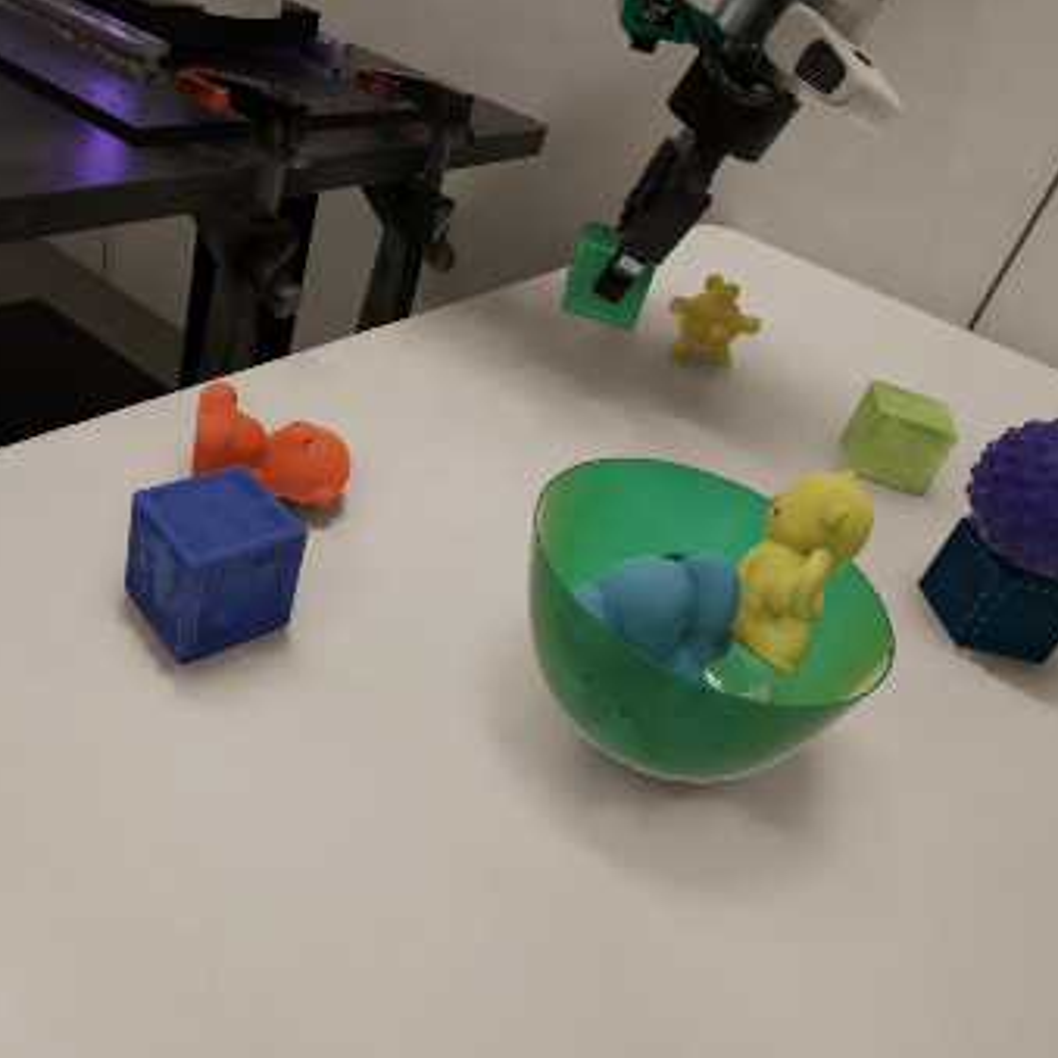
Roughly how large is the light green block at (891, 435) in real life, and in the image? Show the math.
True size ≈ 7.0 cm
Opposite edges: (852, 415), (941, 460)
Size in pixels = √((941 - 852)² + (460 - 415)²) = 100 px
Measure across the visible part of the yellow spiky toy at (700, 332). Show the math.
True size ≈ 6.2 cm
Opposite edges: (673, 352), (739, 306)
Size in pixels = √((739 - 673)² + (352 - 306)²) = 80 px
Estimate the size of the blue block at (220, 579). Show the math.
True size ≈ 7.3 cm
Opposite edges: (195, 478), (237, 645)
Size in pixels = √((237 - 195)² + (645 - 478)²) = 172 px
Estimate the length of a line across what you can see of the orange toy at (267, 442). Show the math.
True size ≈ 8.3 cm
Opposite edges: (197, 426), (352, 462)
Size in pixels = √((352 - 197)² + (462 - 426)²) = 159 px
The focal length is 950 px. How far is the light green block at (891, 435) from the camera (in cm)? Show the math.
Distance from the camera = focal length × true size / size in pixels = 950 × 7.0 / 100 = 66.5 cm
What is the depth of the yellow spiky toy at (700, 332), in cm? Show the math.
Distance from the camera = focal length × true size / size in pixels = 950 × 6.2 / 80 = 73.6 cm
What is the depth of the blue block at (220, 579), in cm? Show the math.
Distance from the camera = focal length × true size / size in pixels = 950 × 7.3 / 172 = 40.3 cm
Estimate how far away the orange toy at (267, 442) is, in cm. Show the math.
Distance from the camera = focal length × true size / size in pixels = 950 × 8.3 / 159 = 49.6 cm
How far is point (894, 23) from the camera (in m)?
1.00
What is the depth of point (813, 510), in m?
0.39
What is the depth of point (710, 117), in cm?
60.4
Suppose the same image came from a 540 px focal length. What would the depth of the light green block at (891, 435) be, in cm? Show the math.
Distance from the camera = focal length × true size / size in pixels = 540 × 7.0 / 100 = 37.8 cm
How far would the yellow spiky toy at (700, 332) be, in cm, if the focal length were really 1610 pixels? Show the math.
Distance from the camera = focal length × true size / size in pixels = 1610 × 6.2 / 80 = 124.8 cm
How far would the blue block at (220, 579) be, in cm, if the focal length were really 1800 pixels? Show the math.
Distance from the camera = focal length × true size / size in pixels = 1800 × 7.3 / 172 = 76.4 cm
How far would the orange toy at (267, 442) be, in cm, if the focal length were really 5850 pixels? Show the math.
Distance from the camera = focal length × true size / size in pixels = 5850 × 8.3 / 159 = 305.4 cm
